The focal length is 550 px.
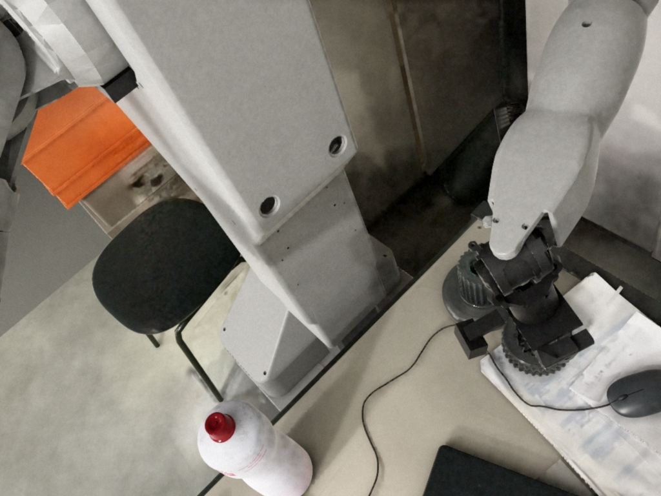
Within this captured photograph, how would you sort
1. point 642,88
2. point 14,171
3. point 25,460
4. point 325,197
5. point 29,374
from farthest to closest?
point 29,374, point 25,460, point 642,88, point 325,197, point 14,171

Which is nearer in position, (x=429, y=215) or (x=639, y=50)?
(x=639, y=50)

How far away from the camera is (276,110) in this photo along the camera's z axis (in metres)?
0.617

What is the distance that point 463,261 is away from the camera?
2.740ft

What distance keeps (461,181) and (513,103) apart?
0.390 metres

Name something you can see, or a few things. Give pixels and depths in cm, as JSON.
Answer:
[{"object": "black chair", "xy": [132, 276], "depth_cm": 154.3}, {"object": "dark grey mouse", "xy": [621, 393], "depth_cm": 73.3}, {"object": "white cleaner bottle", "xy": [241, 453], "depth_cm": 63.1}, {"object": "dark cabinet door", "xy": [454, 85], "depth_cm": 178.8}]

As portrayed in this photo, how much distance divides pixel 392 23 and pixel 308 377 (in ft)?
3.833

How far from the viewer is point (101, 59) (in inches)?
20.77

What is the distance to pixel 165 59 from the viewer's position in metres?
0.500

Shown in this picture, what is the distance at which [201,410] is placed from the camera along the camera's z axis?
1742 millimetres

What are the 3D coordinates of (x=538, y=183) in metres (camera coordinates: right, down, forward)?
(0.211, -0.065, 0.563)

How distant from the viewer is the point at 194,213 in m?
1.627

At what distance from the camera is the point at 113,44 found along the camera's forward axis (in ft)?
1.727

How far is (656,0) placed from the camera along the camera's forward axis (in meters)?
0.636

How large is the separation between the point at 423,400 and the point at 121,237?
1.139m

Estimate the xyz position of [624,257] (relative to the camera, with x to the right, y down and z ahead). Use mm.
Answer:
(875, 28, 1646)

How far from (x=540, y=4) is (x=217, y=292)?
53.18 inches

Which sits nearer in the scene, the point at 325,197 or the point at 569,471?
the point at 569,471
